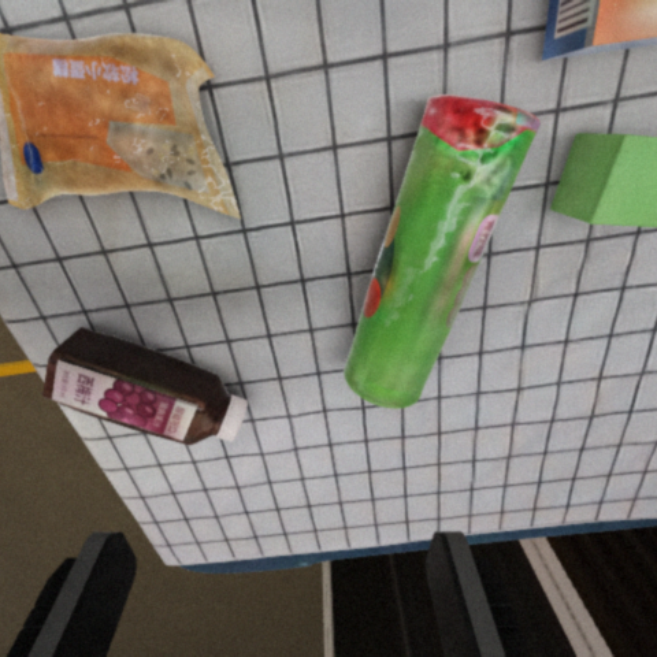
Input: Quick one: depth of the orange food packet at (59, 125)?
Options: 0.118 meters | 0.229 meters | 0.446 meters
Output: 0.229 meters
Input: How wide does the hand have to open to take the dark purple juice bottle at (182, 392)?
Options: 0.034 meters | 0.138 meters | 0.069 meters
Output: 0.069 meters
Input: how far away is the dark purple juice bottle at (182, 392) from the camera in this shot
Options: 0.307 meters | 0.170 meters
Output: 0.307 meters
